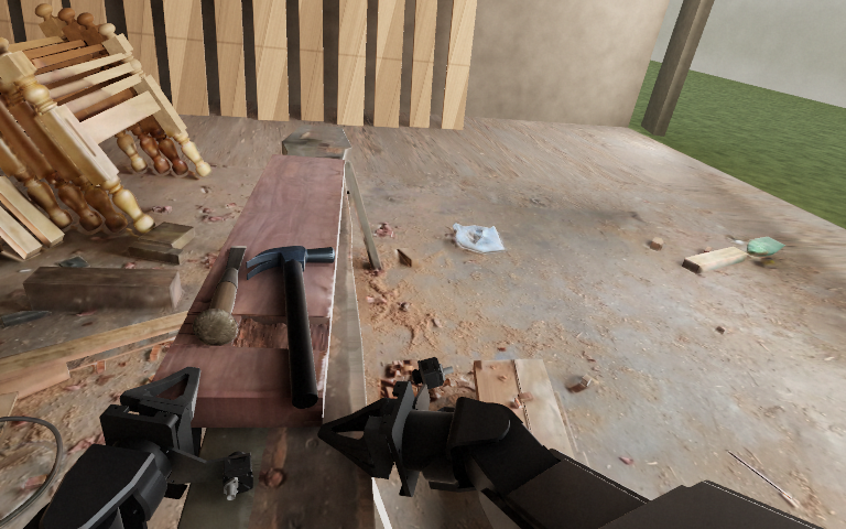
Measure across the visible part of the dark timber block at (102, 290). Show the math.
Real size ≈ 12.2 cm
Endpoints: (102, 268), (102, 311)
Size in the image = 311 − 268 = 43 px
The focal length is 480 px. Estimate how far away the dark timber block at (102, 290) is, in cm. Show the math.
Distance = focal length × real size / size in the image = 480 × 12.2 / 43 = 136.2 cm
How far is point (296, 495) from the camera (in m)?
0.462
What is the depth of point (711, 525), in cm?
25.2
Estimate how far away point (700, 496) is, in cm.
27.7
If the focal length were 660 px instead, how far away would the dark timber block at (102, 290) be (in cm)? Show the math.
Distance = focal length × real size / size in the image = 660 × 12.2 / 43 = 187.3 cm
